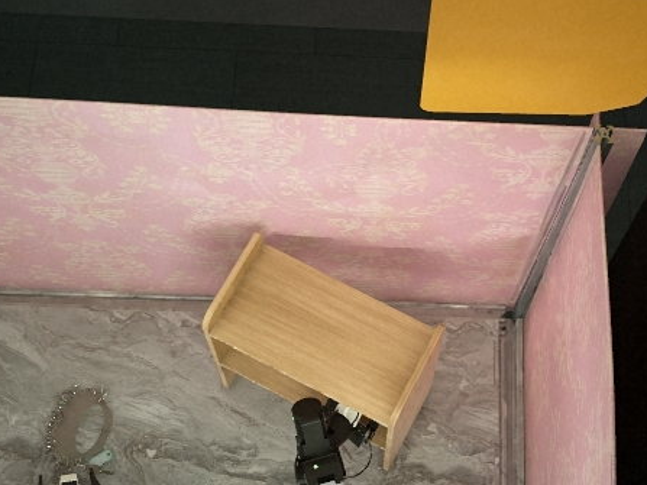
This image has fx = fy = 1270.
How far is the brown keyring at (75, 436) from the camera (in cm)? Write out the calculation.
True size ≈ 16.0 cm
Opposite edges: (69, 464), (86, 388)
Size in pixels = √((86 − 69)² + (464 − 388)²) = 78 px
Depth = focal length × true size ÷ size in pixels = 1270 × 16.0 ÷ 78 = 260.5 cm
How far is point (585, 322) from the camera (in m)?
2.09
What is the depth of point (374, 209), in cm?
232.3
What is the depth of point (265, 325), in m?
2.35
